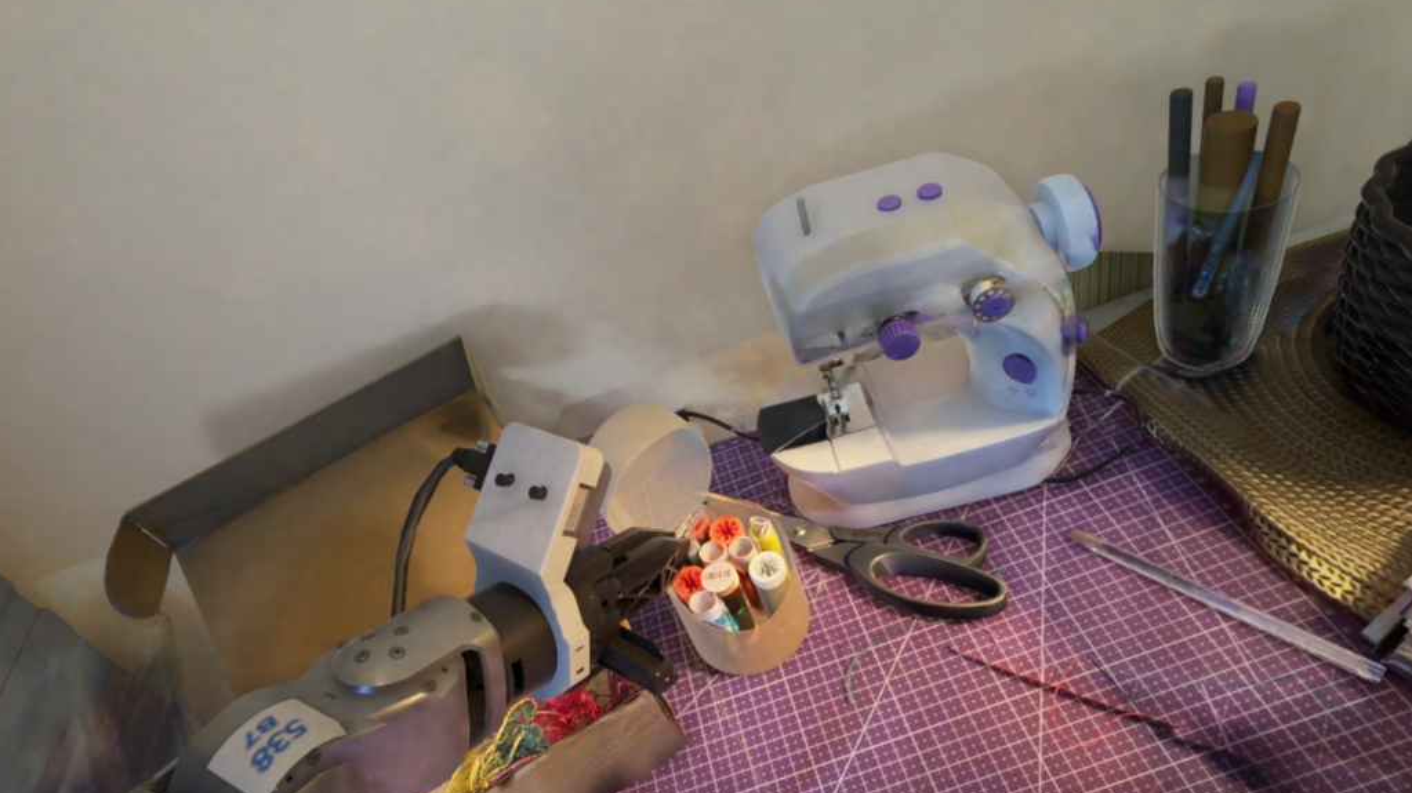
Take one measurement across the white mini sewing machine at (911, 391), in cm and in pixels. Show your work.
Actual size: about 20.4 cm
Opposite edges: (860, 172), (940, 511)
Size in the image = sqrt((940 - 860)^2 + (511 - 172)^2) = 348 px
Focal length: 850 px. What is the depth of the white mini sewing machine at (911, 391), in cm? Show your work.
Depth = focal length * actual size / size in the image = 850 * 20.4 / 348 = 49.8 cm
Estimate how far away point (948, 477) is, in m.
0.487
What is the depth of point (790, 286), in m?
0.410
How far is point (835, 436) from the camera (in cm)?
48.9
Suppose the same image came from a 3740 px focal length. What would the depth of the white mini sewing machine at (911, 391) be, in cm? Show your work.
Depth = focal length * actual size / size in the image = 3740 * 20.4 / 348 = 219.2 cm
